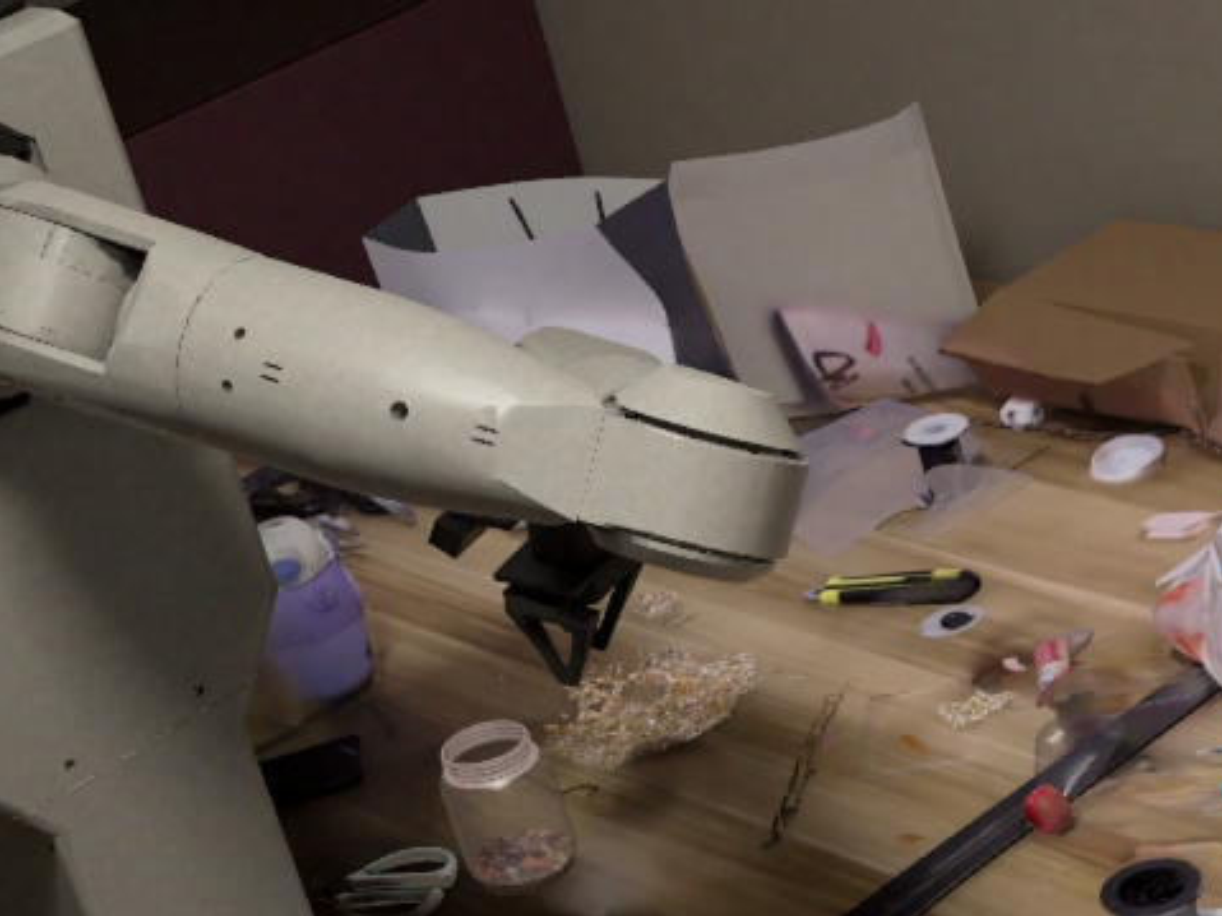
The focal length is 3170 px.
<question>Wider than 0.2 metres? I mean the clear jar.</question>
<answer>No</answer>
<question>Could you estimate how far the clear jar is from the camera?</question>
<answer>Around 2.3 metres</answer>
